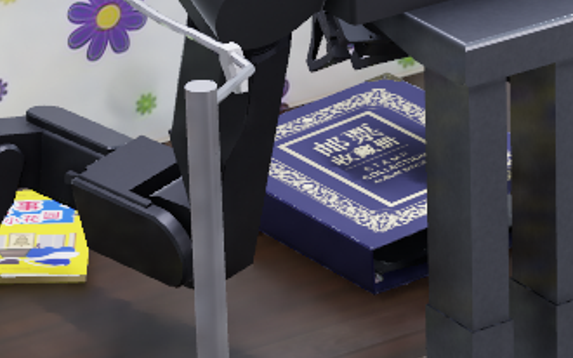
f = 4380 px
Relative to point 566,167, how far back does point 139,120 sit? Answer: 2.5 feet
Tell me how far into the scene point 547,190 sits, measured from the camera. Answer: 13.1 feet
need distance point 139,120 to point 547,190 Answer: 2.7 feet
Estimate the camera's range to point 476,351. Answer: 13.1 feet
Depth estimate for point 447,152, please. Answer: 12.9 feet
